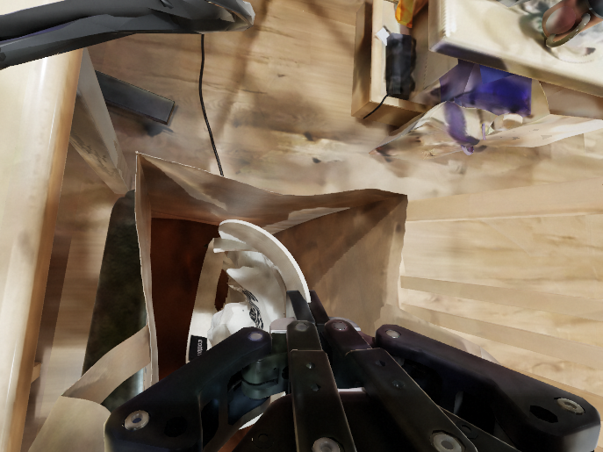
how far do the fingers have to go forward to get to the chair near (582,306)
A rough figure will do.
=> Looks like 10 cm.
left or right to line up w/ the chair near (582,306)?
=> Hmm, right.
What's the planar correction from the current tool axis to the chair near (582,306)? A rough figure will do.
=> You'd move 29 cm right and 6 cm down.
